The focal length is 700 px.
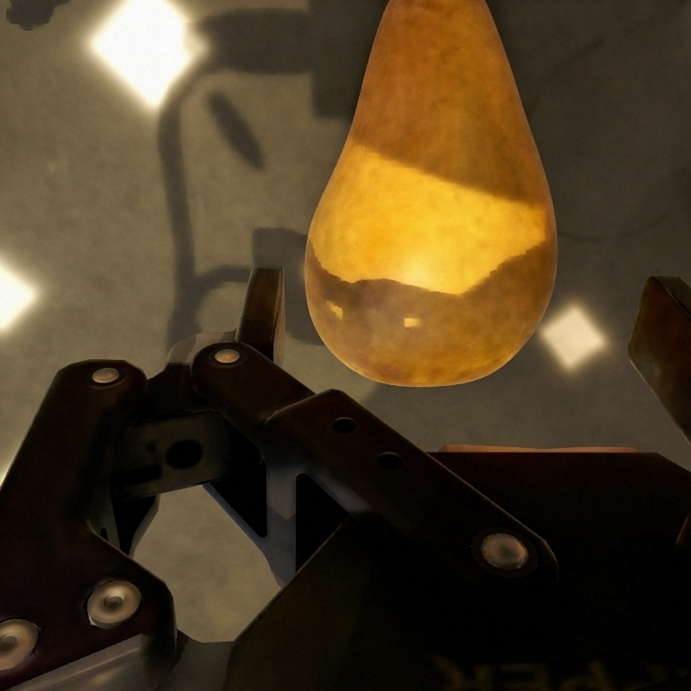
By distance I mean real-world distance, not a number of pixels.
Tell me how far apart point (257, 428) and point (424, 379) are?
0.080 meters

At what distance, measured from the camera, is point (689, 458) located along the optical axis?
26.5cm

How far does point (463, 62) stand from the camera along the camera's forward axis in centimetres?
15.7

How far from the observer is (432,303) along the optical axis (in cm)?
15.6

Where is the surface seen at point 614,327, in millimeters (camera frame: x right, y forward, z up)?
(90, 235, 6)

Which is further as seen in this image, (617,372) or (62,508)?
(617,372)

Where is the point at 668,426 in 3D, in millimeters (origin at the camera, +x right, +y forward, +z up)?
(119, 257, -30)

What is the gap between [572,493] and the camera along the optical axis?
9.2 centimetres

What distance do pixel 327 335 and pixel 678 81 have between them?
12.4 cm

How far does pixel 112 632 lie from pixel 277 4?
164 mm

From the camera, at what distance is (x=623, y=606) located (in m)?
0.076

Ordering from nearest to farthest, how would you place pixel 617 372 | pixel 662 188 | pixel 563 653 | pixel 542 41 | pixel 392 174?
pixel 563 653 < pixel 392 174 < pixel 542 41 < pixel 662 188 < pixel 617 372

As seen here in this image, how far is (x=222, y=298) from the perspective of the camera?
225 millimetres

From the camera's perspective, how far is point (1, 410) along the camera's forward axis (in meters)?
0.243

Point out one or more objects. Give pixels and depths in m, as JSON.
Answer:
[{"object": "brown pear", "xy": [416, 230], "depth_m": 0.153}]

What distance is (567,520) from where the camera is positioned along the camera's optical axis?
87mm

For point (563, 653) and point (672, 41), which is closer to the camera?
point (563, 653)

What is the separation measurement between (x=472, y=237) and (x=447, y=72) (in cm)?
3.8
